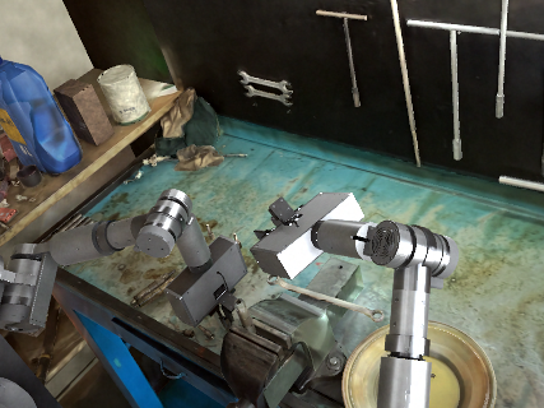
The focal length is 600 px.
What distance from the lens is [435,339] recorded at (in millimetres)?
1016

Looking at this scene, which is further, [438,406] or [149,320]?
[149,320]

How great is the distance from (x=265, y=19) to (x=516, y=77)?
22.10 inches

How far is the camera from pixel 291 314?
0.960 m

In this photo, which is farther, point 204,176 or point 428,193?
point 204,176

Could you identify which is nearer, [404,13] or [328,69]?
[404,13]

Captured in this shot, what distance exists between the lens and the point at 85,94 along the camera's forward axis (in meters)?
1.519

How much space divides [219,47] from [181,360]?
2.492 ft

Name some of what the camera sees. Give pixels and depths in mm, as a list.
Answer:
- grey bench vise (277, 327): 931 mm
- blue oil jug (24, 94): 1415 mm

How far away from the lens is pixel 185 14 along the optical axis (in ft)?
4.892

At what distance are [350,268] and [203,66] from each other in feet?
2.514

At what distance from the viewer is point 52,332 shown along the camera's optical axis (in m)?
1.648

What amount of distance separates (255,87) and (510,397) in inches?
36.39

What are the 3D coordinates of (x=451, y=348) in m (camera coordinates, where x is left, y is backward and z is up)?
(-0.301, -0.996, -0.242)

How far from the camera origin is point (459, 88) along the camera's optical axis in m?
1.140

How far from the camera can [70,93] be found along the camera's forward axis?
1.510 metres

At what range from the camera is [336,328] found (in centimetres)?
111.3

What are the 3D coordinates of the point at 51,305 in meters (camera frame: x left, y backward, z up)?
(0.622, -1.709, -0.286)
